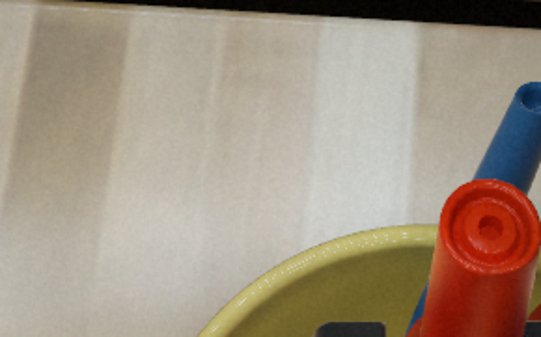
depth of the blue pen @ [517, 131] ... 131 millimeters.
dist the point at [73, 302] to the blue pen @ [517, 131] ... 161 millimeters.
the point at [73, 295] camera depth ... 265 millimeters.
which nearer the point at [73, 302] or the point at [525, 241] ... The point at [525, 241].
the point at [388, 181] ↔ the point at [252, 15] distance ... 60 millimeters.
the point at [252, 15] z distance from camera ... 287 millimeters.
distance from camera to the point at [413, 80] ... 277 millimeters.
